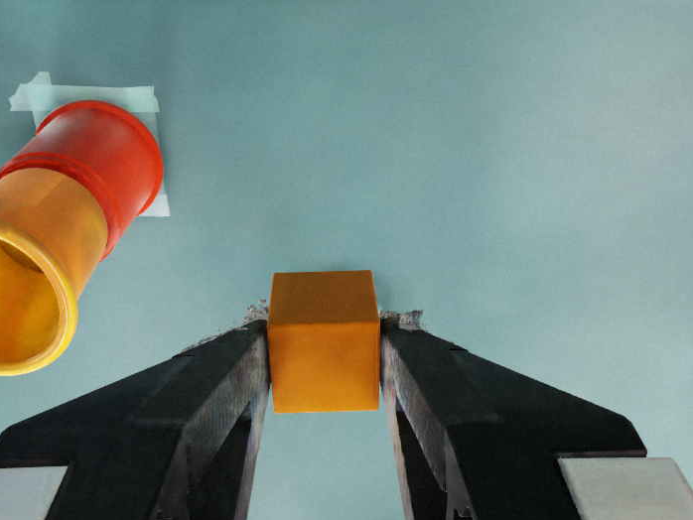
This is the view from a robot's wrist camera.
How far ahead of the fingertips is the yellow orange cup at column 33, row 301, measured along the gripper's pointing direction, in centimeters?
approximately 8.8cm
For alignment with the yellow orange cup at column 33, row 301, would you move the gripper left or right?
left
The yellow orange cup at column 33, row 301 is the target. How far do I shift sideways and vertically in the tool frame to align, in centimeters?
11.3cm left, 4.2cm down
